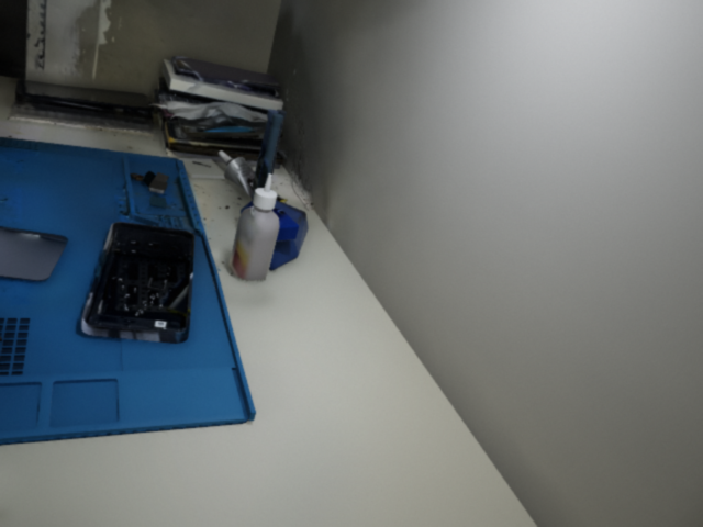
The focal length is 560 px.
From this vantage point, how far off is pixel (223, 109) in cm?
73
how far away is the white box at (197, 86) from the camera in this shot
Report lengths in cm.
75
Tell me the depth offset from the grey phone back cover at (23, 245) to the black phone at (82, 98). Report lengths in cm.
26
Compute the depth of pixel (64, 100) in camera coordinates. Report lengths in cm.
71
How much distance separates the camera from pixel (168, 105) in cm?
73
